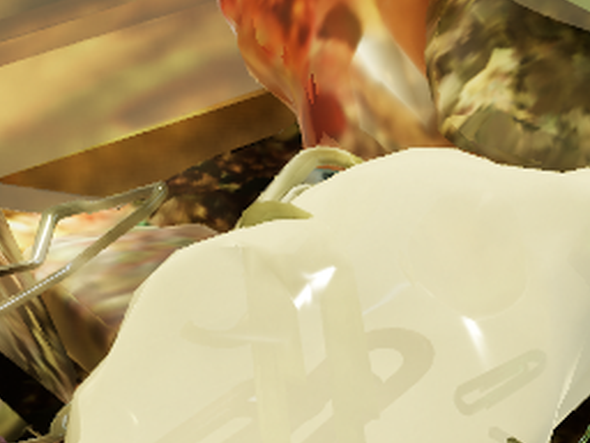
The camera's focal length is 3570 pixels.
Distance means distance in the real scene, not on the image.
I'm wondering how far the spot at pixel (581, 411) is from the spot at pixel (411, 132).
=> 1.7 inches
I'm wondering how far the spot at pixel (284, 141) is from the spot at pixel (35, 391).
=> 2.2 inches
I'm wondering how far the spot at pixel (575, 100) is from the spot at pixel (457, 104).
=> 0.6 inches
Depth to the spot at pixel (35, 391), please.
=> 16.5 inches
